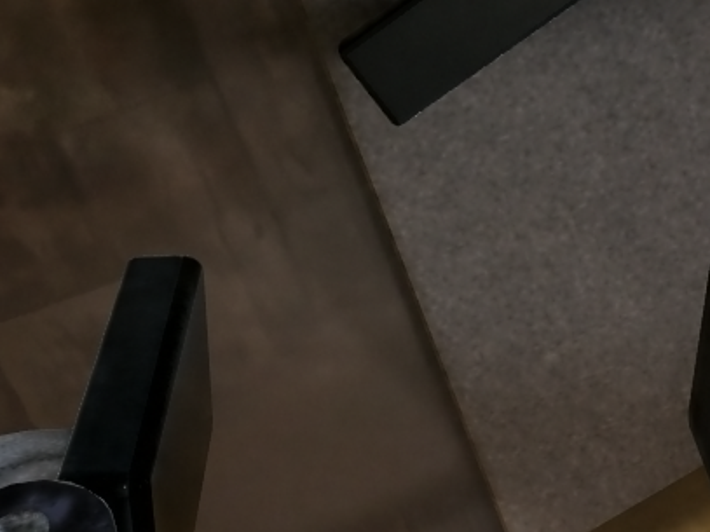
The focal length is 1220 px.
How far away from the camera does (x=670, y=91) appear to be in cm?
107.7

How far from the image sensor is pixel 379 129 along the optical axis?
1.081 m

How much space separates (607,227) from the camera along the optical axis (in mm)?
1138

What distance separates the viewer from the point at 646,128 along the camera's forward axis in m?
1.093

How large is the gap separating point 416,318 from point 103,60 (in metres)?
0.384

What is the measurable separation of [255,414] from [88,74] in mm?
383

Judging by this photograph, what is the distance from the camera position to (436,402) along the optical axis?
1.229m

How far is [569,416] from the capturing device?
1235 millimetres

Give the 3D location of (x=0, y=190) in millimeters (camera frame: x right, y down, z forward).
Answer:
(-320, -68, 1099)

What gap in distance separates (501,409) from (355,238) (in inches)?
9.49

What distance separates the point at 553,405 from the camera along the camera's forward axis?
1.228 metres

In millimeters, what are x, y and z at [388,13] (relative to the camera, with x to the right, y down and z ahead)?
(25, -193, 917)

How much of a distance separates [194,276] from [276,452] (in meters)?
1.146

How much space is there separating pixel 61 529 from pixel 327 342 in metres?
1.107

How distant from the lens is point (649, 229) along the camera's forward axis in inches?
44.92

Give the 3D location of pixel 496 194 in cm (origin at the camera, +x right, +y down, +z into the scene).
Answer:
(13.0, -6.6, 111.6)

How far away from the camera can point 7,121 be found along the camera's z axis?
1068 millimetres
